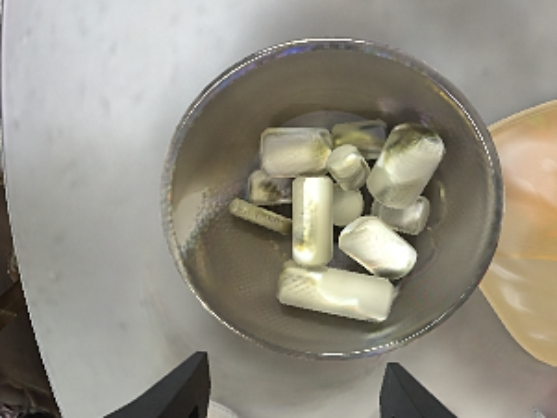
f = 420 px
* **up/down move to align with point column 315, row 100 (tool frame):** Up by 0.06 m
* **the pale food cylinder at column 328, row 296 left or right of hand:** Right
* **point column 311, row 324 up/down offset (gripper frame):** Down by 0.05 m
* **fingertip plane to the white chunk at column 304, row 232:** 0.09 m
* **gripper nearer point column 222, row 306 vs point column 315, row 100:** Point column 222, row 306
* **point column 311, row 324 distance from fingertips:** 0.10 m
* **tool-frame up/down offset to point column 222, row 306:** Down by 0.03 m
